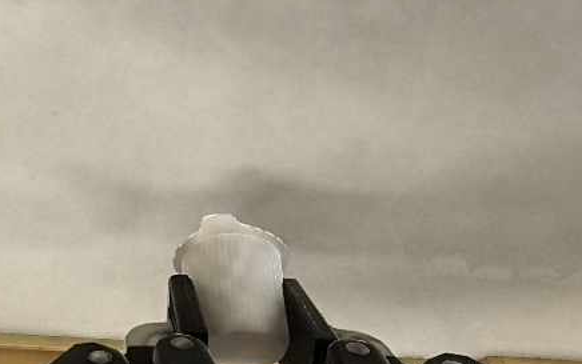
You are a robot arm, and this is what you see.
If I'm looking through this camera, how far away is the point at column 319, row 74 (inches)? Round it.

7 in.

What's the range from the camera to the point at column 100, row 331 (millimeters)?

293 mm.

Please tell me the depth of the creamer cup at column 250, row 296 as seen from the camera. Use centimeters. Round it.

15 cm.

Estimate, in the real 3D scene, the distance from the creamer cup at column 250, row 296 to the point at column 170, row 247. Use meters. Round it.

0.09 m.

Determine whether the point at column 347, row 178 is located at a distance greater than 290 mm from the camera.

No.

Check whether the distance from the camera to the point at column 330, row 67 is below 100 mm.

No.

